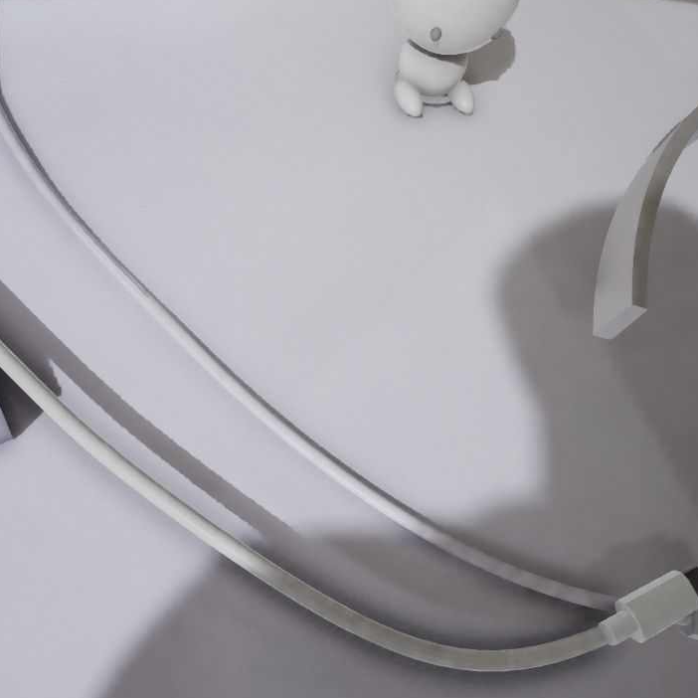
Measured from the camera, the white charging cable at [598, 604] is 13.3 cm away.
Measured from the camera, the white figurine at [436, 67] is 20.4 cm away.
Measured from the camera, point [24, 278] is 15.4 cm away.
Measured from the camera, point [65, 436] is 13.5 cm away.
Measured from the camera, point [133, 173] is 17.8 cm away.
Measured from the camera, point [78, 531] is 12.6 cm away.
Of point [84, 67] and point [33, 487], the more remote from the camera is point [84, 67].
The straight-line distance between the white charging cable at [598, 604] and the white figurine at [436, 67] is 19.9 cm.
